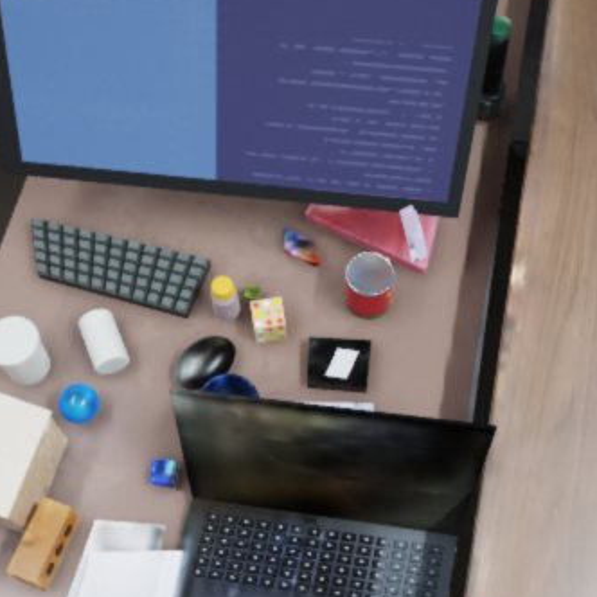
Based on the photo, the length of the keyboard is estimated at 0.26 m.
Taking depth into account, the paper at (x=141, y=540) and the laptop at (x=378, y=495) are 0.32 m apart.
